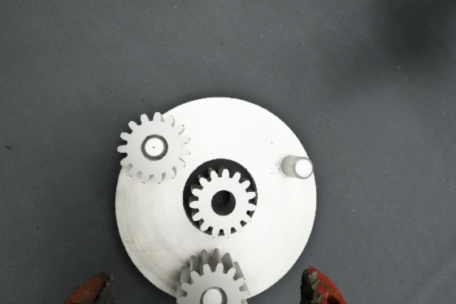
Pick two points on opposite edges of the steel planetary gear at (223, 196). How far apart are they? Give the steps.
Actual span ≈ 3.9 cm
Edges: (223, 166), (223, 230)
Span in pixels = 230 - 166 = 64 px
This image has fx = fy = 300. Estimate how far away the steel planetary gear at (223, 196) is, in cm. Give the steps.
Distance = focal length * actual span / span in pixels = 300 * 3.9 / 64 = 18.3 cm
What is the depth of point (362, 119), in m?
0.234
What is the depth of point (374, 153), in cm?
23.2
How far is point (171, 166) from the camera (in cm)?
17.5
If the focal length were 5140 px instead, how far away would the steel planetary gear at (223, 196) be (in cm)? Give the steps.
Distance = focal length * actual span / span in pixels = 5140 * 3.9 / 64 = 313.2 cm
